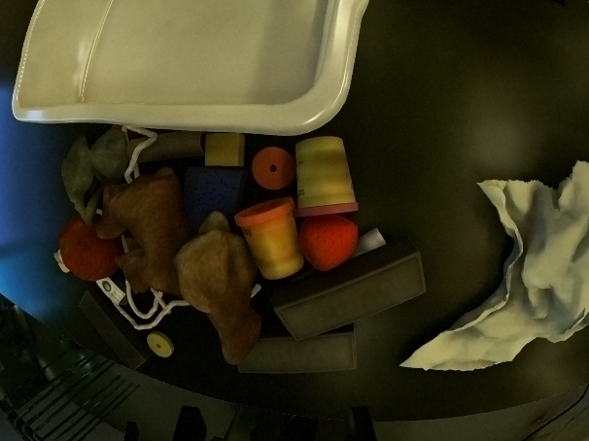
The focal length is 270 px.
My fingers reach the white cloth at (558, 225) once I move 24 centimetres right, 6 centimetres up and 7 centimetres forward.
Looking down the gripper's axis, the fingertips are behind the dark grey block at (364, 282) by 11 centimetres.
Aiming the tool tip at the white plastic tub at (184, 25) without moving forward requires 10 centimetres left and 23 centimetres up.
